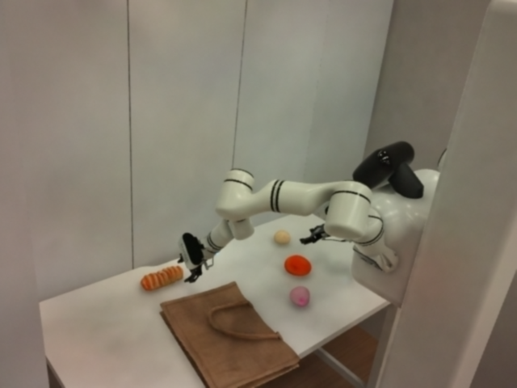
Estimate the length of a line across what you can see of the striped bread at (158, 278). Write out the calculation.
Physical span ≈ 14.4 cm
Edge pixels: (141, 285), (183, 270)
Apparent span = sqrt((183 - 141)^2 + (285 - 270)^2) = 45 px
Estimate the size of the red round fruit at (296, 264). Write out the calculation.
Physical span ≈ 9.4 cm
Edge pixels: (285, 259), (310, 271)
Apparent span = sqrt((310 - 285)^2 + (271 - 259)^2) = 28 px
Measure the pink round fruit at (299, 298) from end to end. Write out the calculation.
Physical span ≈ 6.2 cm
Edge pixels: (299, 286), (299, 306)
Apparent span = 306 - 286 = 20 px
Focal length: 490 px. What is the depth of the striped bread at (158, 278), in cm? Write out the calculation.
Distance from the camera = focal length * physical span / apparent span = 490 * 14.4 / 45 = 156.8 cm
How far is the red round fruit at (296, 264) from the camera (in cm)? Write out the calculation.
Distance from the camera = focal length * physical span / apparent span = 490 * 9.4 / 28 = 164.5 cm
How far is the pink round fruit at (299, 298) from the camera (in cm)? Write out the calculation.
Distance from the camera = focal length * physical span / apparent span = 490 * 6.2 / 20 = 151.9 cm
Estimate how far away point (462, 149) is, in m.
0.942
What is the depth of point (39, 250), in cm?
138.9
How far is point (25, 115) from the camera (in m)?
1.220
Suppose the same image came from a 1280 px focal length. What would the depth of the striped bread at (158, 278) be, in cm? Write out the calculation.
Distance from the camera = focal length * physical span / apparent span = 1280 * 14.4 / 45 = 409.6 cm
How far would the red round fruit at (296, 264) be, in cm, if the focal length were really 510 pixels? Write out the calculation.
Distance from the camera = focal length * physical span / apparent span = 510 * 9.4 / 28 = 171.2 cm
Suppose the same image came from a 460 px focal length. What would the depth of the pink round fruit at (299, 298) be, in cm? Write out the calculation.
Distance from the camera = focal length * physical span / apparent span = 460 * 6.2 / 20 = 142.6 cm
